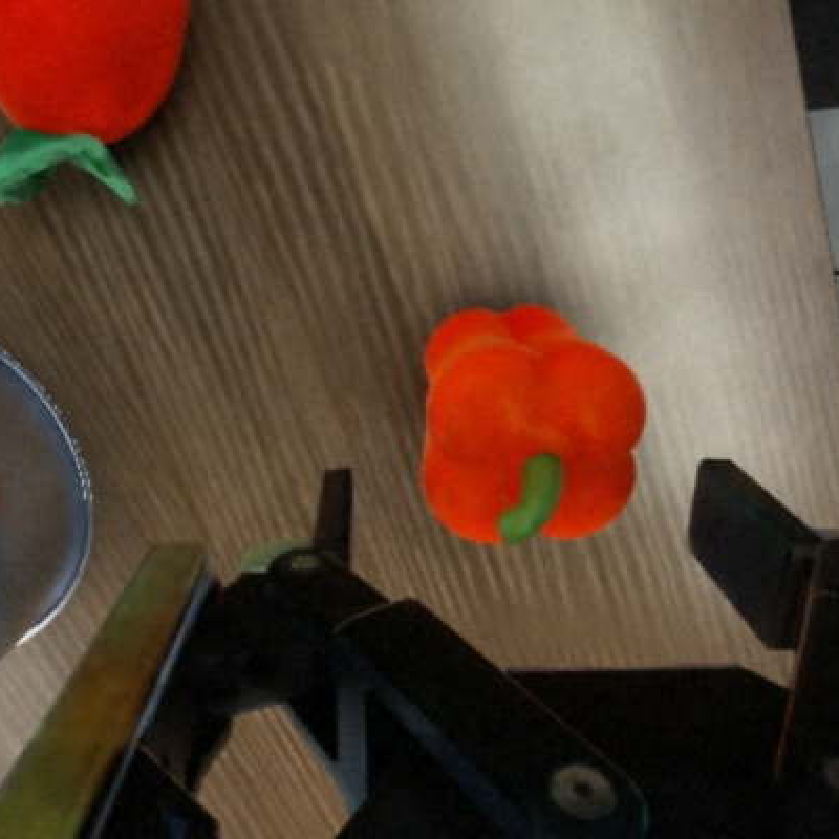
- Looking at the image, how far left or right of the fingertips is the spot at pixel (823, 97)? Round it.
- 0.22 m right
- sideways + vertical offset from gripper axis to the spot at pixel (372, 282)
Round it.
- 0.03 m left, then 0.04 m up
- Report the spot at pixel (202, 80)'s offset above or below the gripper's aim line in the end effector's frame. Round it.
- 0.09 m up
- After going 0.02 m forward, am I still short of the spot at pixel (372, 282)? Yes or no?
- yes
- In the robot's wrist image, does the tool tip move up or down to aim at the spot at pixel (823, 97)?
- up
